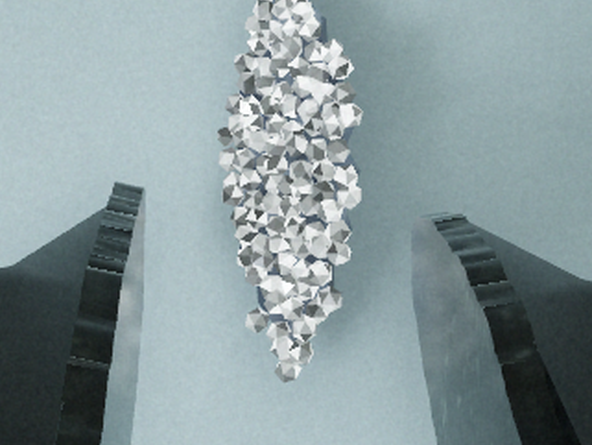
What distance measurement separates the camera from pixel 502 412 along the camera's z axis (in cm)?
9.1

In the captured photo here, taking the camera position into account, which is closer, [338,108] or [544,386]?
[544,386]

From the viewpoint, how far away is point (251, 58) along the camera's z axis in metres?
0.149

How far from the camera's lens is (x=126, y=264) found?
102 millimetres

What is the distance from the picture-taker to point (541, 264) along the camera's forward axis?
11.1 centimetres

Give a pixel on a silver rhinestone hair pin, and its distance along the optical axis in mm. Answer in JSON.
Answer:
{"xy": [308, 128], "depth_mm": 142}

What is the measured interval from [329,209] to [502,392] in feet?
0.160

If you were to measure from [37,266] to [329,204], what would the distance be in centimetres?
4.1

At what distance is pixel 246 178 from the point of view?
0.478 feet

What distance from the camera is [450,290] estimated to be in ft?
0.364

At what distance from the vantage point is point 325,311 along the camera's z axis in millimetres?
137

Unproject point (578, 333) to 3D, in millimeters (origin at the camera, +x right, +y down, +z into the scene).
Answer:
(19, 7, 95)

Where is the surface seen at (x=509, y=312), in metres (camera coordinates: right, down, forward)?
(0.014, 0.006, 0.097)

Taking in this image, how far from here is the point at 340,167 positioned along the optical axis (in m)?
0.138

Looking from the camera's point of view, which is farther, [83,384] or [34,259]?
[34,259]

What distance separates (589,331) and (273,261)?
0.168 feet

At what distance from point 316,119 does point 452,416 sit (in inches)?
1.66

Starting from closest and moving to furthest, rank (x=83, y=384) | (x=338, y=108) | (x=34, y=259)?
1. (x=83, y=384)
2. (x=34, y=259)
3. (x=338, y=108)
